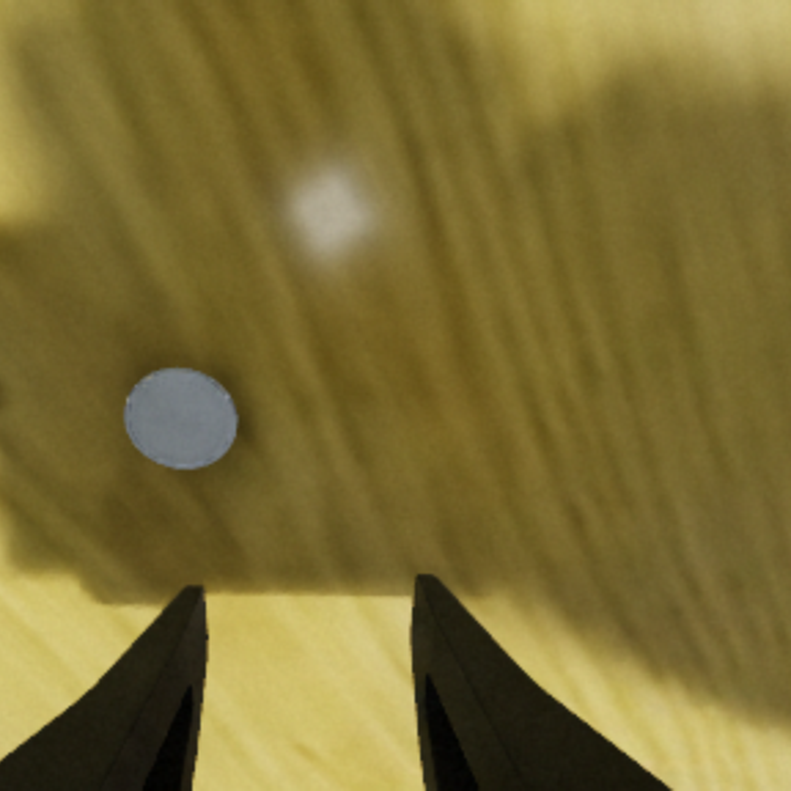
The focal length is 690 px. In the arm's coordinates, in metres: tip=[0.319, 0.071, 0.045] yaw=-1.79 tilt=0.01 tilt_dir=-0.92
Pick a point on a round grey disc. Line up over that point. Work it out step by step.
Round grey disc: at (157, 413)
Going straight down, the gripper lands at: (309, 523)
Gap right in the image ≈ -0.026 m
Gap up in the image ≈ 0.026 m
Image right, in the arm's axes = (cos(yaw), sin(yaw)) = (cos(-1.79), sin(-1.79)) = (-0.217, -0.976)
Image up, in the arm's axes = (-sin(yaw), cos(yaw)) = (0.976, -0.217)
Move = gap right × image right + gap up × image up = -0.026 × (-0.217, -0.976) + 0.026 × (0.976, -0.217) = (0.031, 0.020) m
Target = tip + move = (0.319, 0.071) + (0.031, 0.020) = (0.350, 0.091) m
Length of the move = √(0.031² + 0.020²) = 0.037 m
Lined up before the move (within 0.02 m)? 0.037 ≥ 0.02, so no
